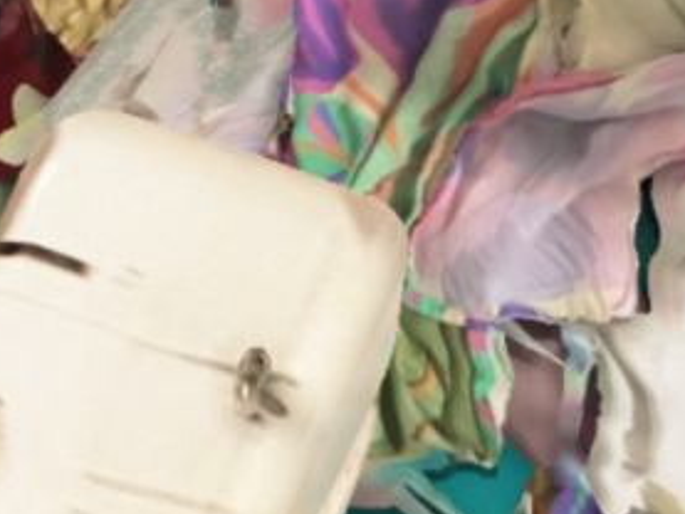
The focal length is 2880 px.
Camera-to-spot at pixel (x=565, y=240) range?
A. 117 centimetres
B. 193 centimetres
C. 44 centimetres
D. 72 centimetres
A
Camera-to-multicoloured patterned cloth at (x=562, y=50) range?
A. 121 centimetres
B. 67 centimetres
A
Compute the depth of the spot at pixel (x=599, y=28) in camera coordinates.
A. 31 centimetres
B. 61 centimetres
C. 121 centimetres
C
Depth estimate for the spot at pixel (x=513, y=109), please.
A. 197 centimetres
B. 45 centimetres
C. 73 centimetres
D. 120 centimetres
D
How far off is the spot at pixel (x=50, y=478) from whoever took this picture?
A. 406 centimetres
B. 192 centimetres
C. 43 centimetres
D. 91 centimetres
D
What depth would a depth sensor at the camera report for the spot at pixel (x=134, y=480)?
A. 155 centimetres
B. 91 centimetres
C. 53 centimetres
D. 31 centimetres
B
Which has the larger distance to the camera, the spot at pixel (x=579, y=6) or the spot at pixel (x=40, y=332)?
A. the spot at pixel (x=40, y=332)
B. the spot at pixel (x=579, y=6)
B
